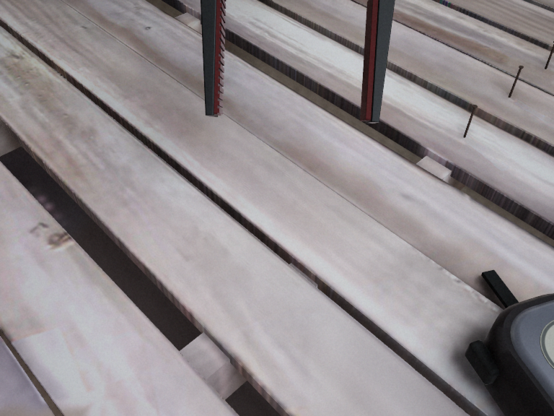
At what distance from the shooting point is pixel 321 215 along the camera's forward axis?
15.67 inches

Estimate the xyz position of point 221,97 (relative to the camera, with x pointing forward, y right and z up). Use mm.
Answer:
(315, -32, 65)

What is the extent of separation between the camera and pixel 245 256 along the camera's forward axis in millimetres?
372

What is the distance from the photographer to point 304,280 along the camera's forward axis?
0.36m

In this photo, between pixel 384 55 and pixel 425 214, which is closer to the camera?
pixel 384 55

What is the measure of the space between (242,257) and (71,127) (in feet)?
0.67

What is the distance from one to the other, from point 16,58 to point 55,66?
3.8 cm

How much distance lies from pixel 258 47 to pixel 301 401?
37.1cm

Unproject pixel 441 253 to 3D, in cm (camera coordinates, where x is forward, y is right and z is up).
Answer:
(38.1, 11.7, -3.2)

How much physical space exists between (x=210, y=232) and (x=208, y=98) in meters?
0.12

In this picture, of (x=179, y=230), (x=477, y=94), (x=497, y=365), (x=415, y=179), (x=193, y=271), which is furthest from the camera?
(x=477, y=94)

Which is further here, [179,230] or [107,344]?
[179,230]

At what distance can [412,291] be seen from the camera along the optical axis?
355 millimetres

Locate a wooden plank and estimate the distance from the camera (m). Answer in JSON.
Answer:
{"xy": [177, 219], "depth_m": 0.394}

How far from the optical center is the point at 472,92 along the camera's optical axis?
50.3 centimetres

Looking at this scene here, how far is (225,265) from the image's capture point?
36.6cm

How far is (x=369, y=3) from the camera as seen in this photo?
0.31 meters

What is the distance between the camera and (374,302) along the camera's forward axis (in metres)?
0.35
